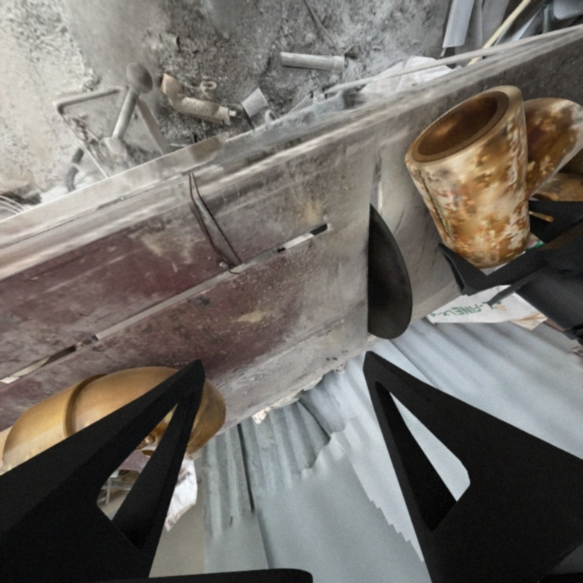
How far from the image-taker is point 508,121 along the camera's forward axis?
0.507 ft

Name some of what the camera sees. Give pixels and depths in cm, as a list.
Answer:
- stained pvc tee fitting (490, 183): 18.4 cm
- pvc profile offcut (463, 17): 67.7 cm
- grey handle (106, 146): 23.5 cm

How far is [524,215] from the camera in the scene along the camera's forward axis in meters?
0.220

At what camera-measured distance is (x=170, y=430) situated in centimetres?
8.8

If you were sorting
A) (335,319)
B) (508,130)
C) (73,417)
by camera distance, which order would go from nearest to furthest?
(508,130) → (73,417) → (335,319)

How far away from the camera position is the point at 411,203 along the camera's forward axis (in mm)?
277

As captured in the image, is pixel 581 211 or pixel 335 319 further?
pixel 335 319

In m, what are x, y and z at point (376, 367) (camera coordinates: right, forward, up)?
(0.041, 0.096, -0.036)

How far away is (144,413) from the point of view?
0.216 feet

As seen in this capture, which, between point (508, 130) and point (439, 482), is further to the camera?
point (508, 130)

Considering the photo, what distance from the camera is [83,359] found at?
0.723 ft

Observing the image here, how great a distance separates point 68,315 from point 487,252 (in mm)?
457

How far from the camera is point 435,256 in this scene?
378mm

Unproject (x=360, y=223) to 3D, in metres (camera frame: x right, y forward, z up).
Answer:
(0.090, 0.263, 0.088)

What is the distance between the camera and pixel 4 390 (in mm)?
206

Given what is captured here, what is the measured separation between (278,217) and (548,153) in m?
0.262

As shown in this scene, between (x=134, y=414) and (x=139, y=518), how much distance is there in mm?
41

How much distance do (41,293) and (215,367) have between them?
8.09 inches
